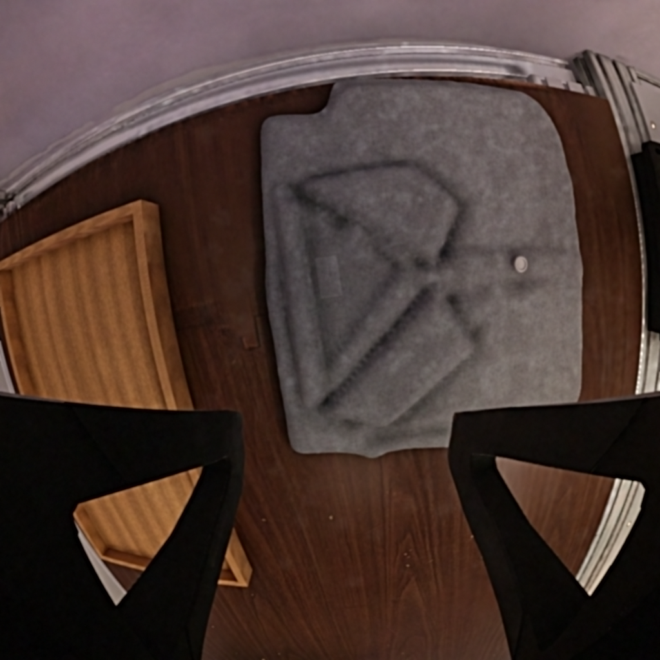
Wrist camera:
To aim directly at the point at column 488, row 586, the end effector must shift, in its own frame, down.
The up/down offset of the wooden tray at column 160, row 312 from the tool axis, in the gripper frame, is 0.025 meters up.
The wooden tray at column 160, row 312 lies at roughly 0.210 meters from the camera.
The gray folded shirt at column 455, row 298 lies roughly 0.154 meters from the fingertips.
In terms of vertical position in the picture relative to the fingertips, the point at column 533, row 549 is further down.
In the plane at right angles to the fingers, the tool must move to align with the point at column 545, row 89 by 0.182 meters right and 0.224 meters up.
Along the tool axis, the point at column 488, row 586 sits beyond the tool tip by 0.167 meters.
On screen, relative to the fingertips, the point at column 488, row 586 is lower.
